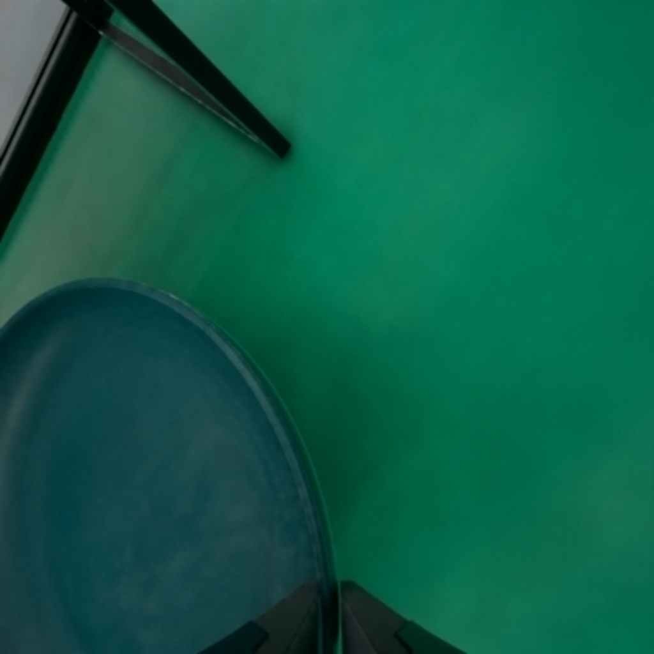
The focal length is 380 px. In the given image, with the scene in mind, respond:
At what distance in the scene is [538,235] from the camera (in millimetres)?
162

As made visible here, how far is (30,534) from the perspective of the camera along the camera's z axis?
183 mm

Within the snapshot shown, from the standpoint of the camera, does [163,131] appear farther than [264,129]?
Yes

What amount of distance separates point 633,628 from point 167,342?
209 millimetres

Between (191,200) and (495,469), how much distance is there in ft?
0.754

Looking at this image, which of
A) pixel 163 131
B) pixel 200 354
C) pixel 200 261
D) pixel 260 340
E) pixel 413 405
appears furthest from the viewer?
pixel 163 131

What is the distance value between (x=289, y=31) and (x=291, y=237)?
124 mm

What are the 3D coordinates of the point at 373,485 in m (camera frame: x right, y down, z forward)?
(0.023, 0.077, 0.184)

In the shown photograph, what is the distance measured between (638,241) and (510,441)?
0.094m

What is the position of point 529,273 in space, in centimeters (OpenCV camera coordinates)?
(8.7, -2.3, 16.2)

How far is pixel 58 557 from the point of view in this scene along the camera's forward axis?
0.582 ft

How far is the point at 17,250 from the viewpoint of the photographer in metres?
0.320

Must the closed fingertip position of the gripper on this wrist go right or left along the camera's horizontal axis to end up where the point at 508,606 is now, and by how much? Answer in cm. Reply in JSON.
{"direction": "right", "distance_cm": 7.5}

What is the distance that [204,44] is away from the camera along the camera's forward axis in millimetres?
248

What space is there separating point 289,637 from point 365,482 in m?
0.123

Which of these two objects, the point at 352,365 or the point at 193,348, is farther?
the point at 352,365

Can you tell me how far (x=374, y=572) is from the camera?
7.12 inches

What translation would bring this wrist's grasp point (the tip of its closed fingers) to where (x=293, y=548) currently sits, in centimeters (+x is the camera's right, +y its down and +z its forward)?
(-1.2, -0.1, 1.8)

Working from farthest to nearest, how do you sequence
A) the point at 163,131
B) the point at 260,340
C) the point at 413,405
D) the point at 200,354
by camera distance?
the point at 163,131, the point at 260,340, the point at 413,405, the point at 200,354

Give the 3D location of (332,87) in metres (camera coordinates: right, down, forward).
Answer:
(0.003, -0.132, 0.207)

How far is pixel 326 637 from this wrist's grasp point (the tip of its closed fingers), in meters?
0.014

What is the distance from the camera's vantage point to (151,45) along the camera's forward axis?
0.268 meters

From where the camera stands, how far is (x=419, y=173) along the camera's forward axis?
184 millimetres

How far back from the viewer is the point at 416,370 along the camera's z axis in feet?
0.587

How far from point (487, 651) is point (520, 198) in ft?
0.640

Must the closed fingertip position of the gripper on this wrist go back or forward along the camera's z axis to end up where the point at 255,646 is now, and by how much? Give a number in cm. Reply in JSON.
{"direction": "back", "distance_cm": 4.4}

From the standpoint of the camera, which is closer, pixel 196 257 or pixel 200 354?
pixel 200 354
